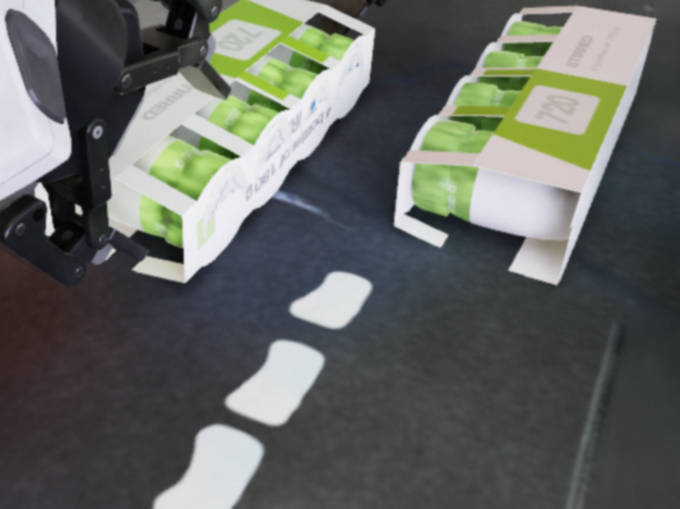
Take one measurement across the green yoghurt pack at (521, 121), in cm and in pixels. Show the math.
True size ≈ 10.5 cm
Edge pixels: (451, 94), (609, 157)
Size in pixels = √((609 − 451)² + (157 − 94)²) = 170 px
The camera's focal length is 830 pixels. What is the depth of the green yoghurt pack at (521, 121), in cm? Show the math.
Distance from the camera = focal length × true size / size in pixels = 830 × 10.5 / 170 = 51.3 cm
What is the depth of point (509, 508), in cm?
34.3
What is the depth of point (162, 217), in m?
0.445
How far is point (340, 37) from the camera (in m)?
0.579
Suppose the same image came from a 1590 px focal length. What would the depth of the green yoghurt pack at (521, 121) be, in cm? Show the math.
Distance from the camera = focal length × true size / size in pixels = 1590 × 10.5 / 170 = 98.2 cm
